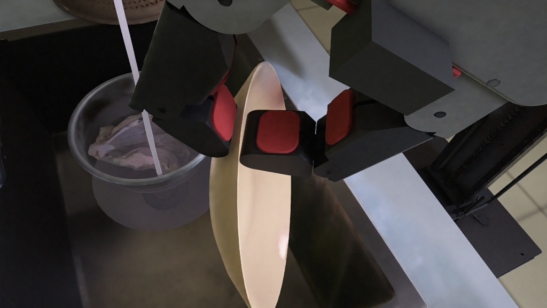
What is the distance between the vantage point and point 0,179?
365 mm

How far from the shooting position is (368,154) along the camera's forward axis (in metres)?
0.23

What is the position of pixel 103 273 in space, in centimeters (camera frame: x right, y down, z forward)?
(-27.7, 19.4, 59.1)

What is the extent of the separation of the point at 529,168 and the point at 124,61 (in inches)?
36.50

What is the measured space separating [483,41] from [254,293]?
0.29 meters

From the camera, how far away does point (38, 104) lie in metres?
0.68

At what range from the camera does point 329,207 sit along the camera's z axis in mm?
487

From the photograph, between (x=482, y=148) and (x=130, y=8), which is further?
(x=482, y=148)

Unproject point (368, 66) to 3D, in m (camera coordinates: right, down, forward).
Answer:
(0.033, -0.030, 0.125)

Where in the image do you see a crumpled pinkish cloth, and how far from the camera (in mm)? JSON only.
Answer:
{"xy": [108, 133], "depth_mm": 676}

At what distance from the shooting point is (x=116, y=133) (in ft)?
2.23

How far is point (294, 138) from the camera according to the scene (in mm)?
253

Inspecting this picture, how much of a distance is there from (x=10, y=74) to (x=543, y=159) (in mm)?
1086

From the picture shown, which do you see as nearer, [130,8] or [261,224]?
[261,224]

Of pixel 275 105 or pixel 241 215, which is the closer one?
pixel 241 215

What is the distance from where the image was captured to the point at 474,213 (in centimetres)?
100.5

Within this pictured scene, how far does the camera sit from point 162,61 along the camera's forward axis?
174mm

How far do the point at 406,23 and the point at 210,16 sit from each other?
75mm
